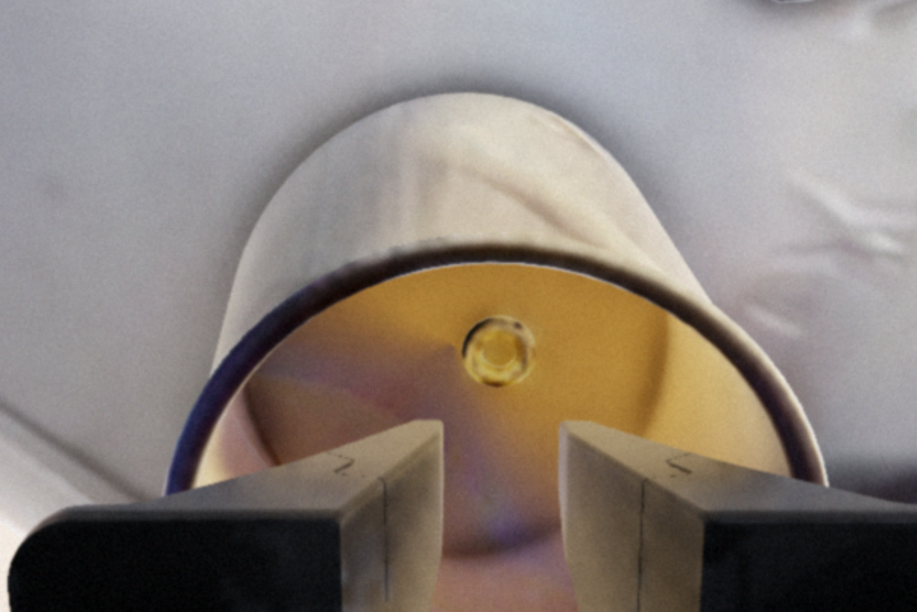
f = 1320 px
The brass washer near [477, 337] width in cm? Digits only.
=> 1.3
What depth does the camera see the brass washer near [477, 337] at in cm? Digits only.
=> 22.9
